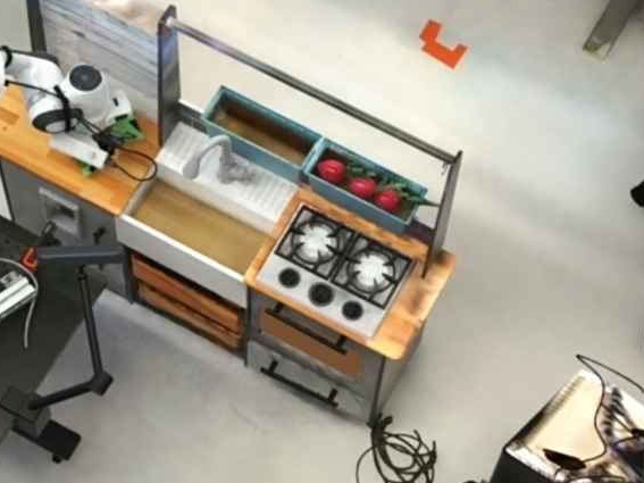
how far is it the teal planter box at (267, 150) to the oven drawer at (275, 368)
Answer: about 0.64 meters
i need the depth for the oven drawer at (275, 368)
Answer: about 4.72 meters
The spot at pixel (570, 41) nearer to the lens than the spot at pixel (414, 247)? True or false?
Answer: false
